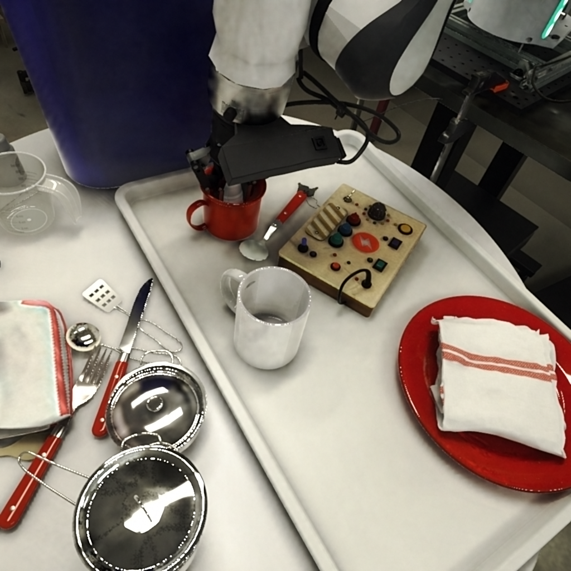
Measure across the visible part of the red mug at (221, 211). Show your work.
Real span ≈ 10.2 cm
Opposite edges: (186, 215), (260, 208)
Span in pixels = √((260 - 186)² + (215 - 208)²) = 74 px
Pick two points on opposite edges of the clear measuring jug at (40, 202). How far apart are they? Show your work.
Real span ≈ 9.6 cm
Opposite edges: (40, 159), (40, 231)
Span in pixels = 231 - 159 = 72 px
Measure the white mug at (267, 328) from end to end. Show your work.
Real span ≈ 12.1 cm
Opposite edges: (264, 267), (270, 369)
Span in pixels = √((270 - 264)² + (369 - 267)²) = 102 px
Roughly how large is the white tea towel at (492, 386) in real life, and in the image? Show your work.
Real span ≈ 13.7 cm
Opposite edges: (431, 386), (555, 388)
Span in pixels = √((555 - 431)² + (388 - 386)²) = 124 px
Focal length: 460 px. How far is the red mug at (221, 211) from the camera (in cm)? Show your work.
Distance from the camera = focal length · real span / span in pixels = 460 · 10.2 / 74 = 63.4 cm
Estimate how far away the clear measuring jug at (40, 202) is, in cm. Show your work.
Distance from the camera = focal length · real span / span in pixels = 460 · 9.6 / 72 = 61.3 cm
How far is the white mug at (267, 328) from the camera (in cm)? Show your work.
Distance from the camera = focal length · real span / span in pixels = 460 · 12.1 / 102 = 54.6 cm
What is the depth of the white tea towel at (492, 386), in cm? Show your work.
Distance from the camera = focal length · real span / span in pixels = 460 · 13.7 / 124 = 50.8 cm
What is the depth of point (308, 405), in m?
0.530
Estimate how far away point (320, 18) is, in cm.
43.4
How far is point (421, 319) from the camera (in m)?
0.605
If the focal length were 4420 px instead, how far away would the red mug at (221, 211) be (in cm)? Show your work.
Distance from the camera = focal length · real span / span in pixels = 4420 · 10.2 / 74 = 609.2 cm
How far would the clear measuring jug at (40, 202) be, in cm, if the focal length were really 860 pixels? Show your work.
Distance from the camera = focal length · real span / span in pixels = 860 · 9.6 / 72 = 114.7 cm
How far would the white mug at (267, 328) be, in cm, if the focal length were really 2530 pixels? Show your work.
Distance from the camera = focal length · real span / span in pixels = 2530 · 12.1 / 102 = 300.1 cm
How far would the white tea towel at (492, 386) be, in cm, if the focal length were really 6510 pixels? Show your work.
Distance from the camera = focal length · real span / span in pixels = 6510 · 13.7 / 124 = 719.2 cm
